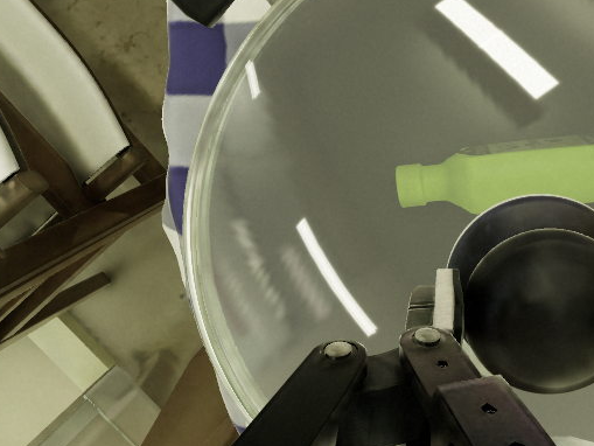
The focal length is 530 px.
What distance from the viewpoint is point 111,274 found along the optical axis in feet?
4.171

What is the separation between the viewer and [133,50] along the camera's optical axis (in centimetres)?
110.9

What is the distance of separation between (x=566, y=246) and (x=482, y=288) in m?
0.026

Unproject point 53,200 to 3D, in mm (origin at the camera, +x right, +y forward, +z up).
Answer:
(-246, 662, 35)

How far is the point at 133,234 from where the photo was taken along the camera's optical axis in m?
1.229

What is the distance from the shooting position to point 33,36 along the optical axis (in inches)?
27.40

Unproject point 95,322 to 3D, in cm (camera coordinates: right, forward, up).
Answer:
(-38.9, 131.6, -18.9)

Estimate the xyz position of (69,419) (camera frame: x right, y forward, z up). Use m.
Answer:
(-0.378, 1.183, -0.338)

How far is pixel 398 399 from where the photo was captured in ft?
0.365

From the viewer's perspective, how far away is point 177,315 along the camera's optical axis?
4.137 feet

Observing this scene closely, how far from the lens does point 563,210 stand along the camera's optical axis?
0.144 meters

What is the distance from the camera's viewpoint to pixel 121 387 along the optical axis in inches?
51.11

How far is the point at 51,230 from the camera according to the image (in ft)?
2.006
